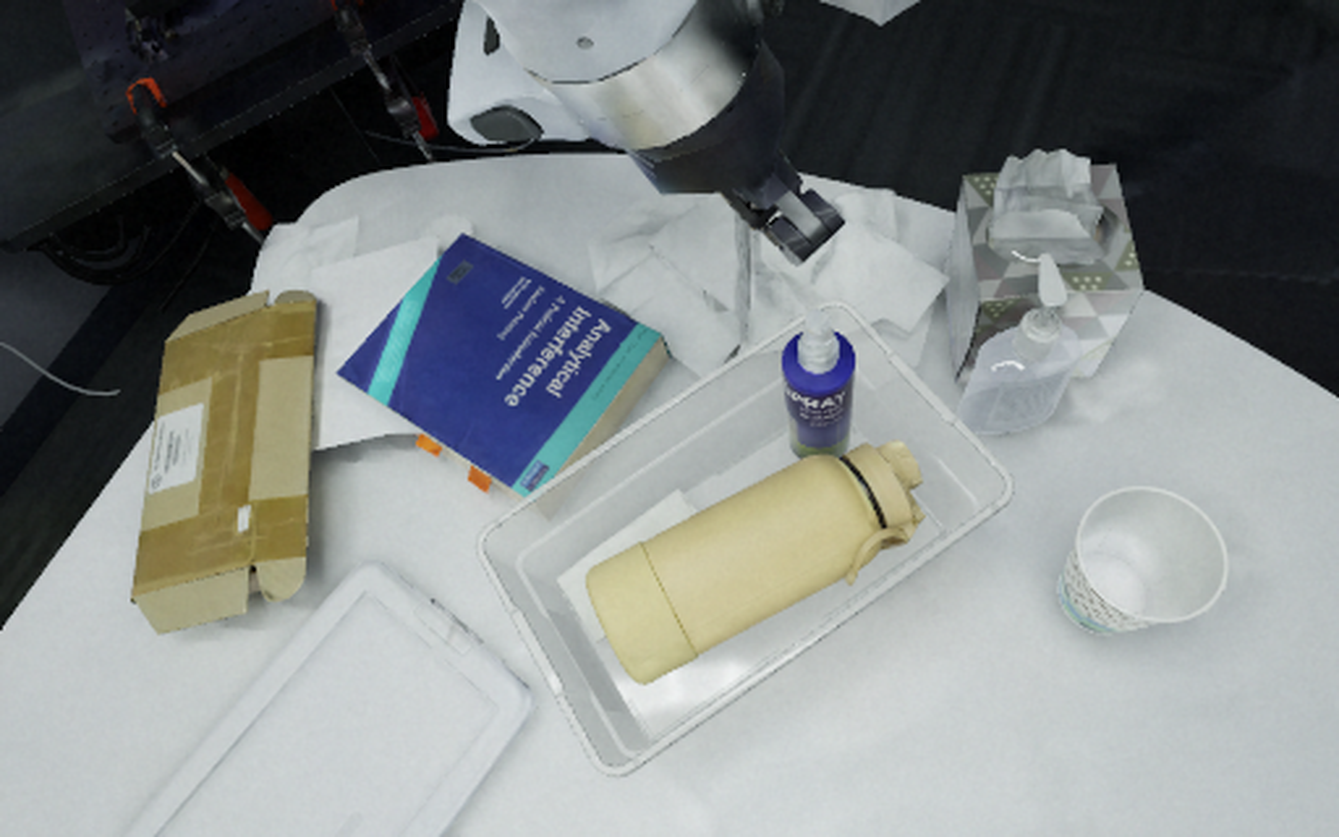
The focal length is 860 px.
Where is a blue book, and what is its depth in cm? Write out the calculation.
Pixel: (490, 317)
Edges: (431, 453), (573, 290)
Apparent size = sqrt((573 - 431)^2 + (453 - 290)^2) = 216 px
Actual size: about 19.2 cm
Depth = focal length * actual size / apparent size = 860 * 19.2 / 216 = 76.4 cm
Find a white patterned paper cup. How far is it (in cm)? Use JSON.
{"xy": [1123, 555], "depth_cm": 63.4}
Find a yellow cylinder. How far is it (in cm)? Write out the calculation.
Pixel: (825, 495)
Edges: (604, 633), (873, 495)
Apparent size = sqrt((873 - 604)^2 + (633 - 495)^2) = 302 px
Actual size: about 21.1 cm
Depth = focal length * actual size / apparent size = 860 * 21.1 / 302 = 60.1 cm
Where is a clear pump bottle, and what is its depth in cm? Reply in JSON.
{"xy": [1021, 393], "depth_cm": 63.5}
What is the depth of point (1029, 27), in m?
1.82
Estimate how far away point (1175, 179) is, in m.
1.61
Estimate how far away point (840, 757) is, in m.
0.62
